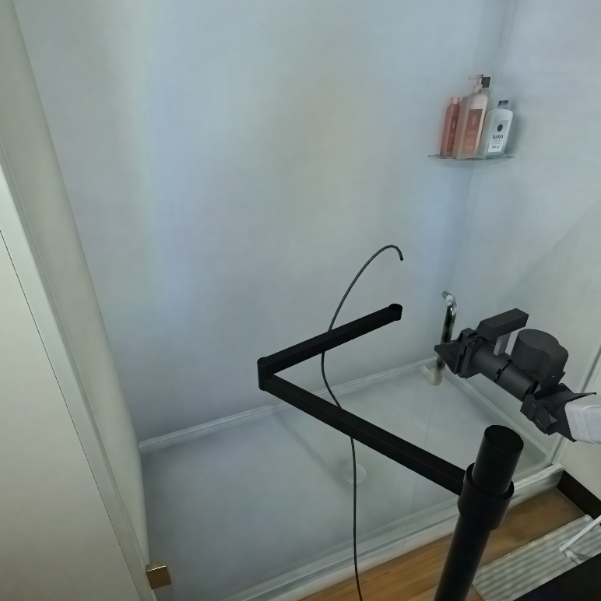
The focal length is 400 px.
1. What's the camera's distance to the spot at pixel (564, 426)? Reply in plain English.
637 millimeters, roughly.
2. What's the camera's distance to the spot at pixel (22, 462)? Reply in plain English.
715 millimeters, roughly.
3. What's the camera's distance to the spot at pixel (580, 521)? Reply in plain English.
1612 millimeters, roughly.
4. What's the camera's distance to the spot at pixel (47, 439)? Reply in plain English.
715 millimeters, roughly.
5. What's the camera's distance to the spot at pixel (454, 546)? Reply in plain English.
481 millimeters, roughly.
